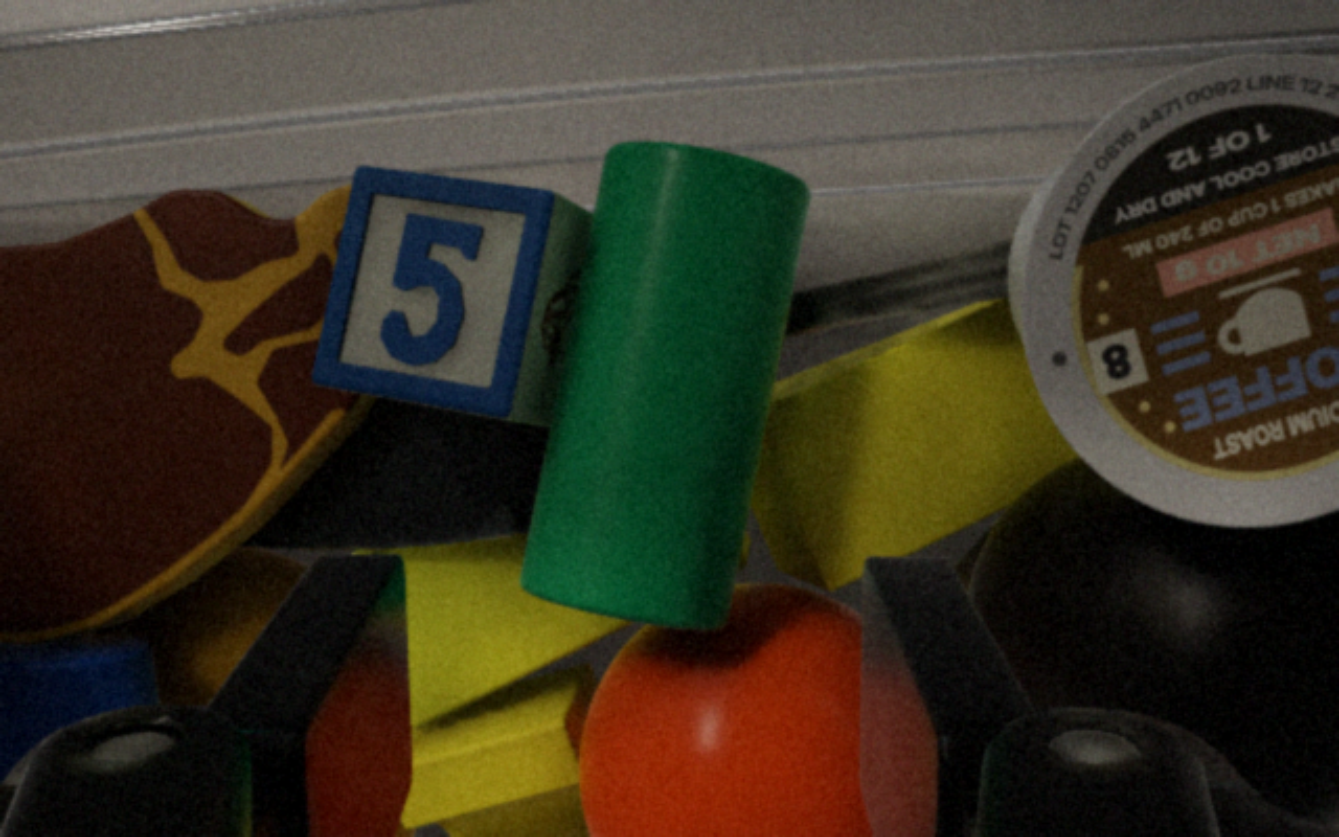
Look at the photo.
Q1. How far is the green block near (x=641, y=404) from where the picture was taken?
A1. About 18.8 cm.

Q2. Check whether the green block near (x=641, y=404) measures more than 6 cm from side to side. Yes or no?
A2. No.

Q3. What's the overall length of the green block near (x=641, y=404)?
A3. About 6.0 cm, I think.

